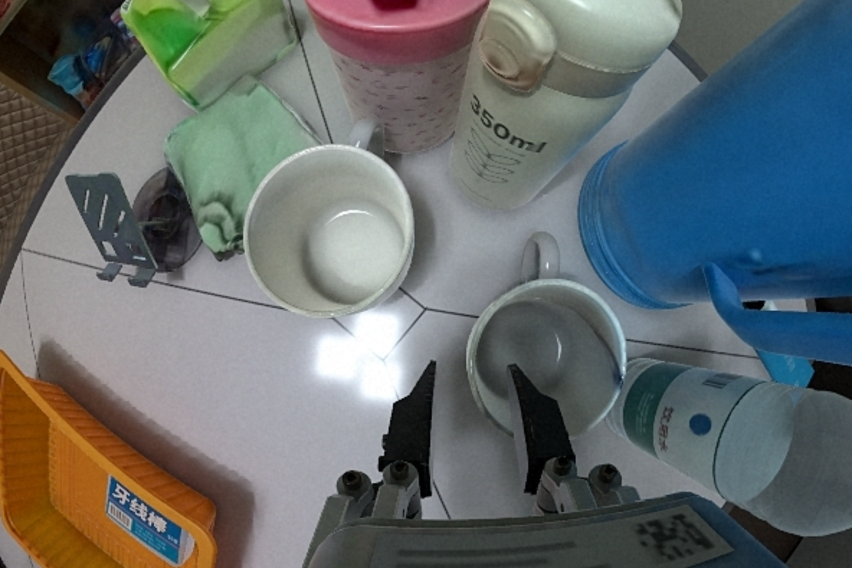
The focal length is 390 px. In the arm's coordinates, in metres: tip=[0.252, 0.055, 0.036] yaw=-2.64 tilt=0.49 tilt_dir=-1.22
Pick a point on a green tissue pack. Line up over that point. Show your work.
Green tissue pack: pixel (203, 7)
Spot straight below the gripper: (455, 349)
Offset right in the picture: about -0.157 m
Offset up in the picture: about 0.199 m
Picture right, in the arm's axes = (cos(yaw), sin(yaw)) = (cos(-2.64), sin(-2.64)) = (-0.877, -0.481)
Picture up, in the arm's axes = (-sin(yaw), cos(yaw)) = (0.481, -0.877)
Move = offset right * picture right + offset up * picture up = -0.157 * (-0.877, -0.481) + 0.199 * (0.481, -0.877) = (0.233, -0.099) m
New position = tip + move = (0.252, 0.055) + (0.233, -0.099) = (0.485, -0.044) m
Distance to move = sqrt(0.233^2 + (-0.099)^2) = 0.253 m
Lined up before moving (within 0.02 m)? 0.253 >= 0.02, so no
